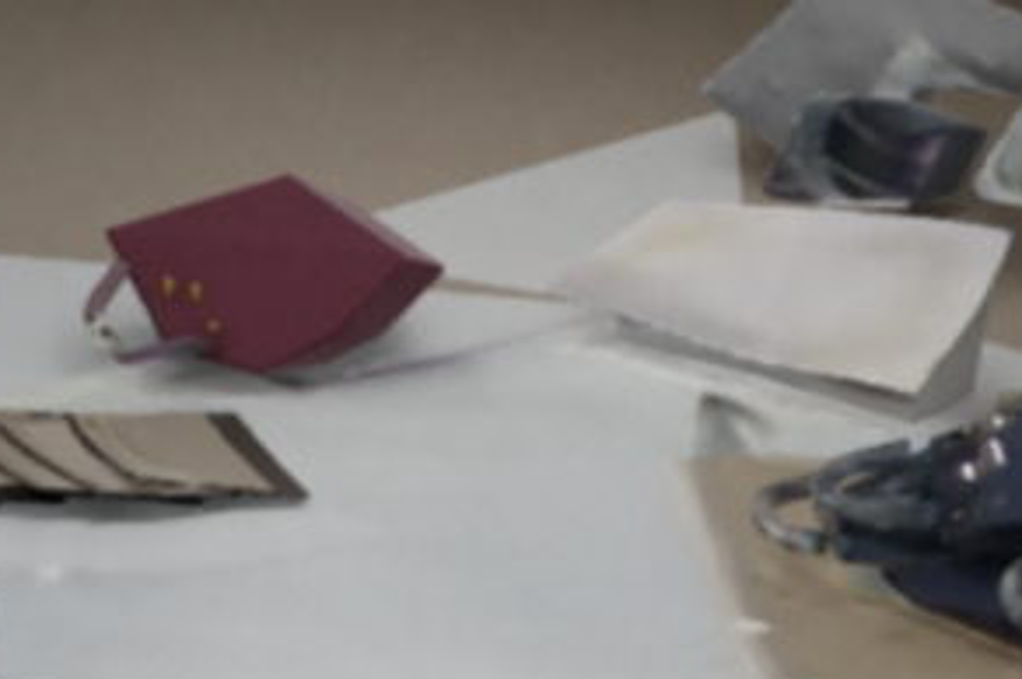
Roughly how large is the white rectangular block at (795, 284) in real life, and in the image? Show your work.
Actual size ≈ 36.5 cm
Edge pixels: (613, 238), (982, 332)
Size in pixels = √((982 − 613)² + (332 − 238)²) = 381 px
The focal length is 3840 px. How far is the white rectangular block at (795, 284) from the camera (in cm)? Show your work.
Depth = focal length × actual size ÷ size in pixels = 3840 × 36.5 ÷ 381 = 367.9 cm
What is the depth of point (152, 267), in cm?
341.9
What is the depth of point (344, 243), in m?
3.45
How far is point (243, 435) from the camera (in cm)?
329.6
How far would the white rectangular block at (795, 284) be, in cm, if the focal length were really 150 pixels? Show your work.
Depth = focal length × actual size ÷ size in pixels = 150 × 36.5 ÷ 381 = 14.4 cm
